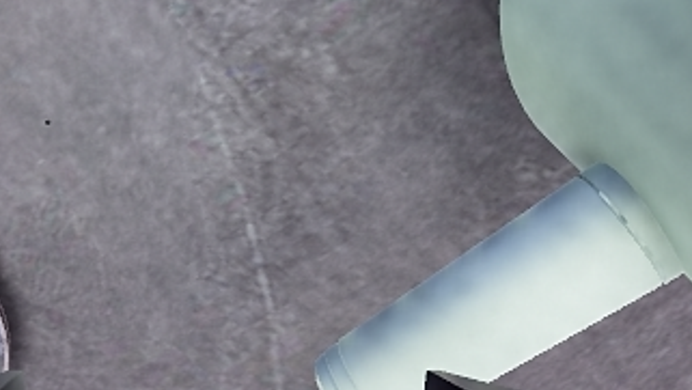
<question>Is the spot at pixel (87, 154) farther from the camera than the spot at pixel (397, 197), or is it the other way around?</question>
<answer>The spot at pixel (397, 197).</answer>
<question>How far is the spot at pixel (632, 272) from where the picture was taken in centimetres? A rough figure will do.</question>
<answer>20 cm.</answer>
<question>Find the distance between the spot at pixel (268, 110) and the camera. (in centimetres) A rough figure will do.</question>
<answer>29 cm.</answer>
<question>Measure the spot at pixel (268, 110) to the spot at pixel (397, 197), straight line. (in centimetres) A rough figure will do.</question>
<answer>7 cm.</answer>
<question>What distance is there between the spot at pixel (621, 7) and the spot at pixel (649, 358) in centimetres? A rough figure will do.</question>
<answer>30 cm.</answer>
